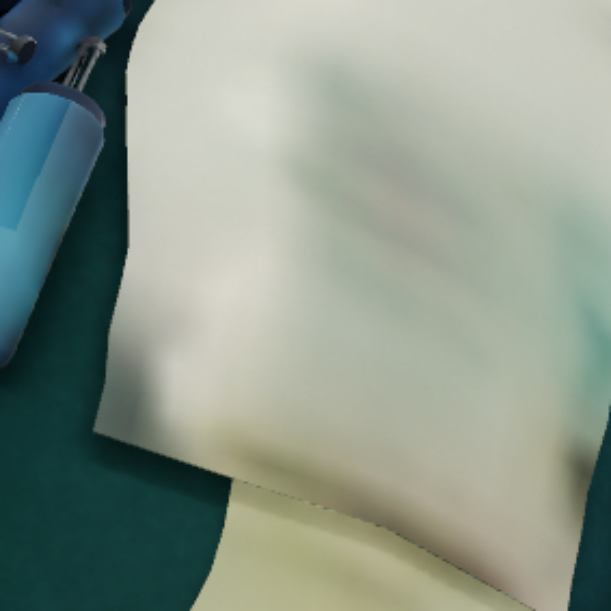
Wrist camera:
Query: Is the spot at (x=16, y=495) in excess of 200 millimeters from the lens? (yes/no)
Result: no
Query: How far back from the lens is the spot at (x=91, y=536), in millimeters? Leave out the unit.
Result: 149
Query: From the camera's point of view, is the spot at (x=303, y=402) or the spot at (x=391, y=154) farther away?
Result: spot at (x=391, y=154)
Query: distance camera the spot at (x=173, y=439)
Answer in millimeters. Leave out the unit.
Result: 161
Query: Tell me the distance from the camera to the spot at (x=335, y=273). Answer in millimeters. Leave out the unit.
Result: 195
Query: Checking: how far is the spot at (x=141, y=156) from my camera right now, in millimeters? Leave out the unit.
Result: 196
